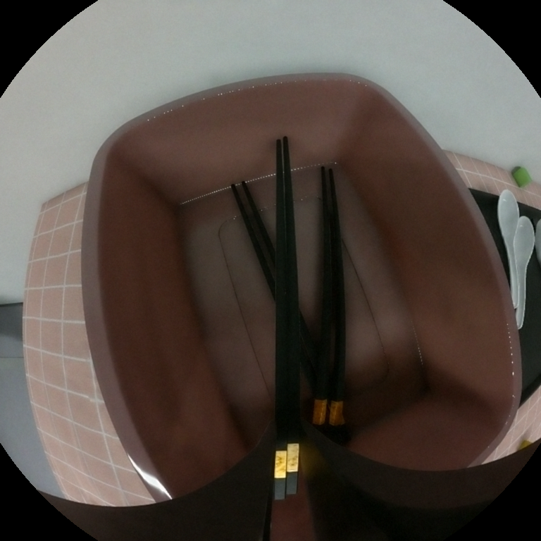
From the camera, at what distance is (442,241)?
11.6cm

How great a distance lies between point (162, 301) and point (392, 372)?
0.179 metres

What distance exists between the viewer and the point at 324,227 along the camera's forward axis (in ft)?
0.560

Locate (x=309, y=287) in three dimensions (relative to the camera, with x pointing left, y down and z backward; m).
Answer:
(-0.030, 0.013, -0.167)

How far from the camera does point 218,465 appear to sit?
9.6 centimetres

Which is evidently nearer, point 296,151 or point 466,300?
point 466,300

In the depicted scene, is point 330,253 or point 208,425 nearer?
point 208,425

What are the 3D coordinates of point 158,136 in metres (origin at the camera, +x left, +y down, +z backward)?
(0.080, -0.095, -0.122)

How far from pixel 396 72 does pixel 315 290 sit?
0.721 feet

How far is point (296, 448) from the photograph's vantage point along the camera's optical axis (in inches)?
3.38

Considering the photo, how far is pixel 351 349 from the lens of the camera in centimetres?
15.5

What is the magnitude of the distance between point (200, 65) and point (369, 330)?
0.829ft

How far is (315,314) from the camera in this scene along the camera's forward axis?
0.531 ft

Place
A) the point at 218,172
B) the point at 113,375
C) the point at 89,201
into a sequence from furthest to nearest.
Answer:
the point at 218,172, the point at 89,201, the point at 113,375

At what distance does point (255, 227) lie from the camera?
0.590ft

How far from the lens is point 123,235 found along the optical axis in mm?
107

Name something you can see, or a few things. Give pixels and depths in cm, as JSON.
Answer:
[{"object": "white spoon", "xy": [508, 212], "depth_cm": 17.1}]

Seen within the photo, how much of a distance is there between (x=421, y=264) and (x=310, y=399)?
13.1 centimetres
